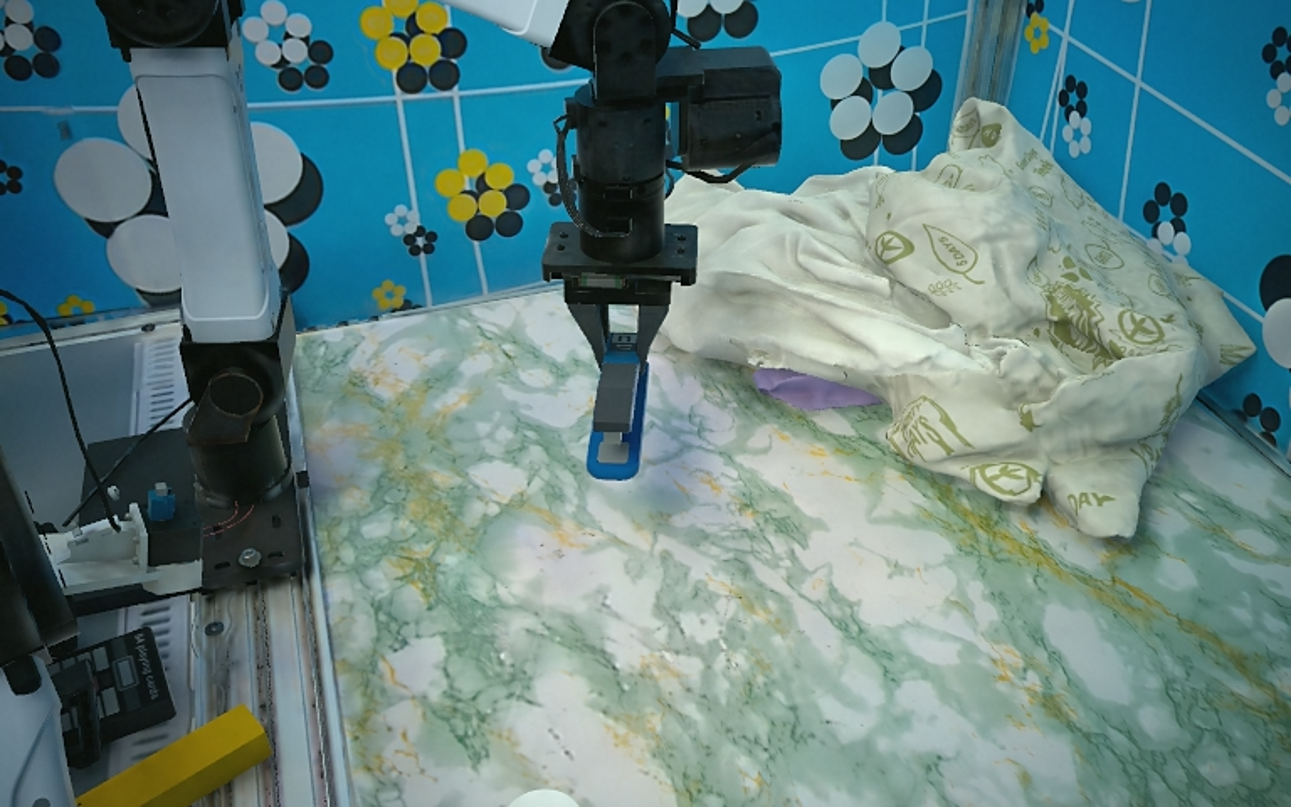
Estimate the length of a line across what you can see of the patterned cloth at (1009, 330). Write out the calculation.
Physical span ≈ 29.0 cm
Edge pixels: (869, 212), (1159, 458)
Span in the image = √((1159 - 869)² + (458 - 212)²) = 380 px
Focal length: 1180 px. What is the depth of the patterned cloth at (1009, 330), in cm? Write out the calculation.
Distance from the camera = focal length · physical span / span in the image = 1180 · 29.0 / 380 = 90.1 cm
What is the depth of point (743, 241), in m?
1.01
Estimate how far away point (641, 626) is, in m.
0.77
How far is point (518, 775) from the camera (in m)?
0.68
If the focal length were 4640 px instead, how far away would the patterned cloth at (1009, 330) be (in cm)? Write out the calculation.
Distance from the camera = focal length · physical span / span in the image = 4640 · 29.0 / 380 = 354.1 cm
